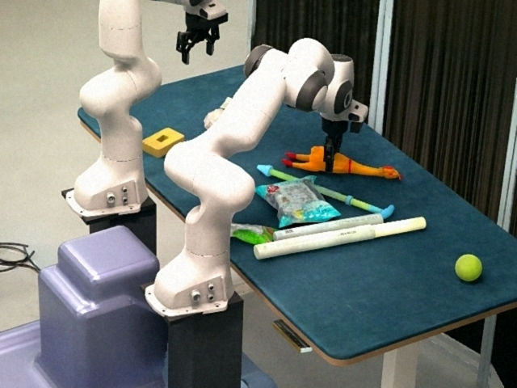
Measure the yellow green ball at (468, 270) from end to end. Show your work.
True span ≈ 6.7 cm
Edges: (468, 254), (468, 281)
Span in pixels = 281 - 254 = 27 px
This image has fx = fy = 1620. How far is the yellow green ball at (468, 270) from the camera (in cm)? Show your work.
Distance from the camera = focal length · true span / span in pixels = 1620 · 6.7 / 27 = 402.0 cm
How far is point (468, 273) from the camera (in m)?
4.11
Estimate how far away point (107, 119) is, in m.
4.21
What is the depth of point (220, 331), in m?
4.06
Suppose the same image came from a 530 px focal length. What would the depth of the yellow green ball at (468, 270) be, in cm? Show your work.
Distance from the camera = focal length · true span / span in pixels = 530 · 6.7 / 27 = 131.5 cm
